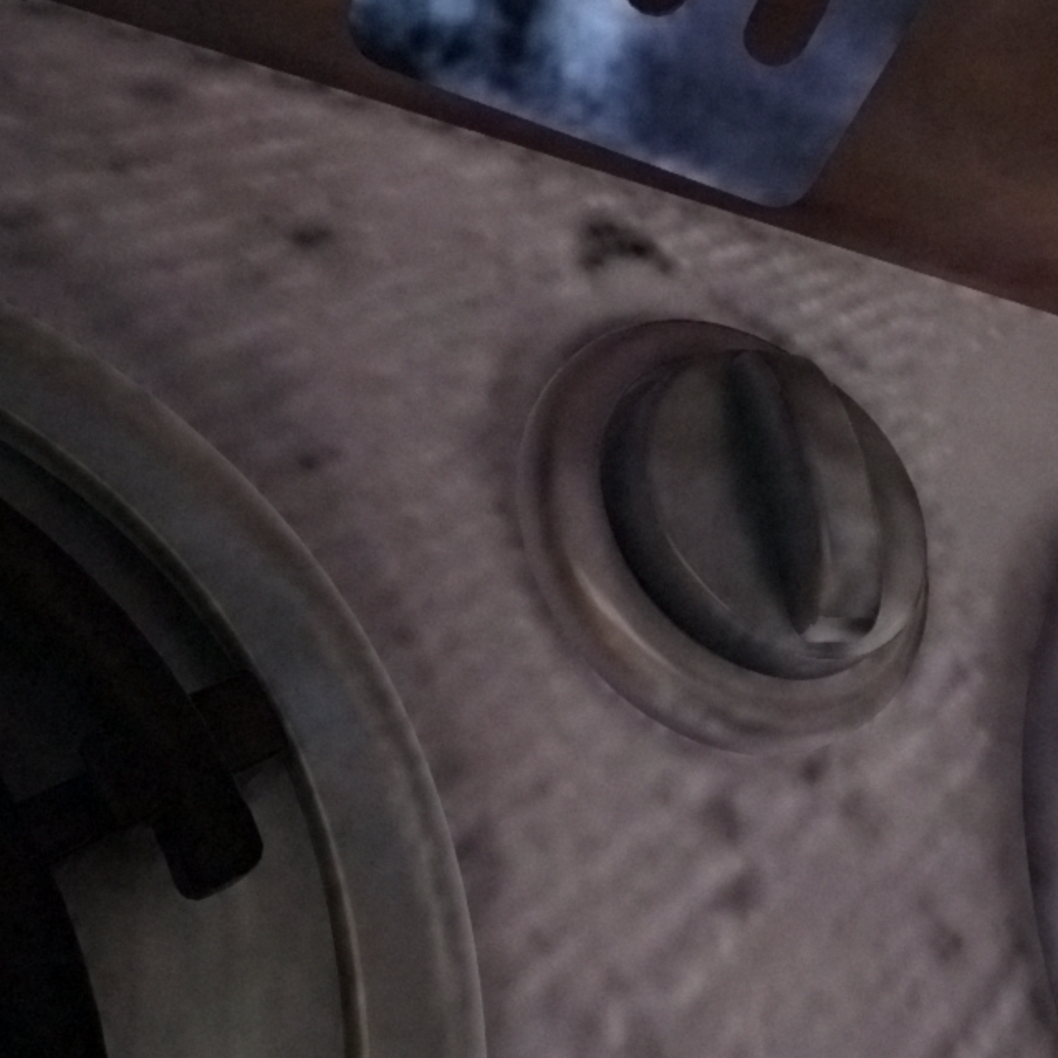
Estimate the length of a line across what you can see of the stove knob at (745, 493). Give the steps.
Real size ≈ 3.7 cm
Edges: (646, 394), (893, 640)
Size in pixels = √((893 - 646)² + (640 - 394)²) = 349 px
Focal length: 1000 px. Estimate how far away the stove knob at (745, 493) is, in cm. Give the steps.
Distance from the camera = focal length × real size / size in pixels = 1000 × 3.7 / 349 = 10.6 cm
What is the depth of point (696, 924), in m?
0.093
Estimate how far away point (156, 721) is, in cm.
6.3
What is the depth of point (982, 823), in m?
0.115
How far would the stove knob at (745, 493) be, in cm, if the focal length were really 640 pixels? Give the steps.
Distance from the camera = focal length × real size / size in pixels = 640 × 3.7 / 349 = 6.8 cm
